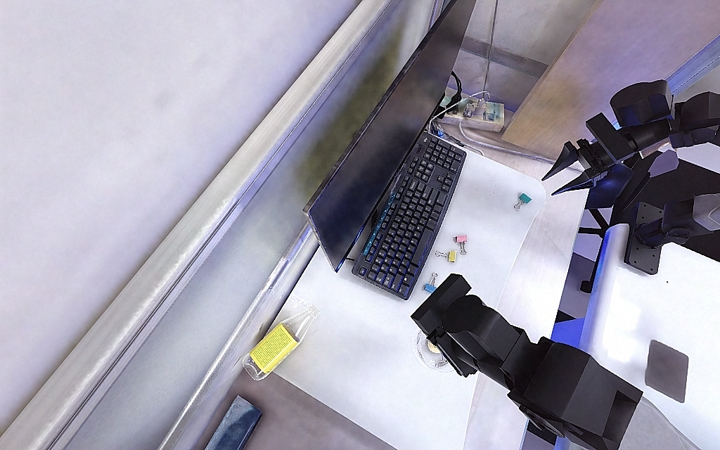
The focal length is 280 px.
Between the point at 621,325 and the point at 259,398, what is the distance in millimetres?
868

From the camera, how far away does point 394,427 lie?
0.563 meters

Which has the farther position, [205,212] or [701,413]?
[701,413]

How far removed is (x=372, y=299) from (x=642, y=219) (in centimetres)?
76.7

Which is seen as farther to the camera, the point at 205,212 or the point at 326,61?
the point at 326,61

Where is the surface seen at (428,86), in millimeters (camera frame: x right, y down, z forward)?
(127, -256, 522)

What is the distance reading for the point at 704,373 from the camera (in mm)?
648

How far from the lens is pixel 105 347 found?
10.03 inches

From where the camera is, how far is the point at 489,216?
72.9 cm

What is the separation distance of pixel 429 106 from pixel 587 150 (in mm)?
325

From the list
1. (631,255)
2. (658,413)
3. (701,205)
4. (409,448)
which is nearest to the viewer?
(658,413)

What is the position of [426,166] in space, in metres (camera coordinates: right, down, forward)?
(0.176, -0.155, 0.746)

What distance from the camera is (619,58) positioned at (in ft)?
1.925

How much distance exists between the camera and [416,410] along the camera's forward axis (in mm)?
574

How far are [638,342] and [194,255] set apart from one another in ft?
3.116

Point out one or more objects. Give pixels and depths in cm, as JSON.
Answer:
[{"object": "black monitor", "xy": [409, 106], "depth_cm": 46.3}, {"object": "black keyboard", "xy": [417, 224], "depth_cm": 69.3}]

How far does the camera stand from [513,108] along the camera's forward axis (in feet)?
3.035

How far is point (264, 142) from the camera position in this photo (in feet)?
1.103
